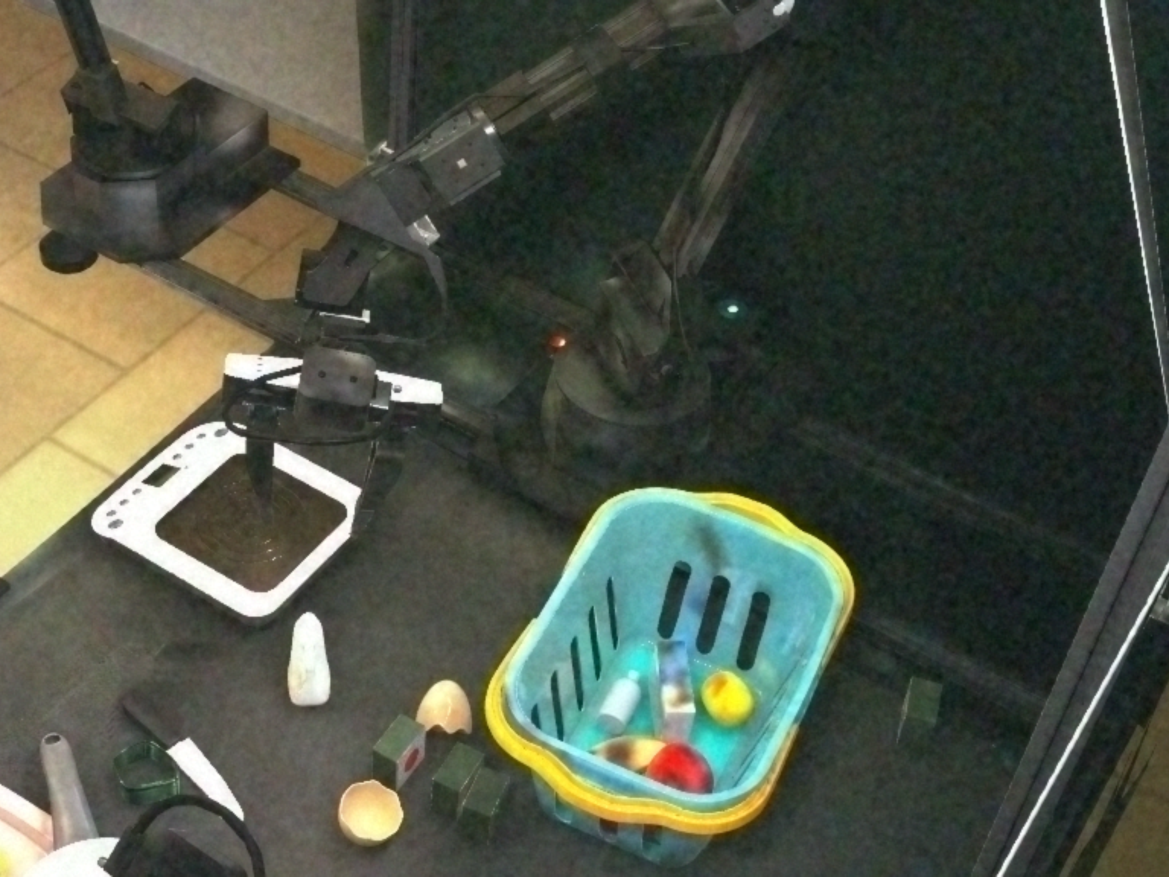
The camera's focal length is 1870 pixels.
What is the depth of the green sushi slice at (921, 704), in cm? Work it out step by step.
Actual size ≈ 4.9 cm
Edges: (911, 747), (927, 680)
Apparent size = √((927 − 911)² + (747 − 680)²) = 69 px
Depth = focal length × actual size ÷ apparent size = 1870 × 4.9 ÷ 69 = 132.8 cm
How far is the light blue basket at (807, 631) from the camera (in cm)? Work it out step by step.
Actual size ≈ 26.6 cm
Edges: (588, 832), (739, 494)
Apparent size = √((739 − 588)² + (832 − 494)²) = 370 px
Depth = focal length × actual size ÷ apparent size = 1870 × 26.6 ÷ 370 = 134.4 cm
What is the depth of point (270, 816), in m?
1.28
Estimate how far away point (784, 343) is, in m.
1.61
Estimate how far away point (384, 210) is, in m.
1.21
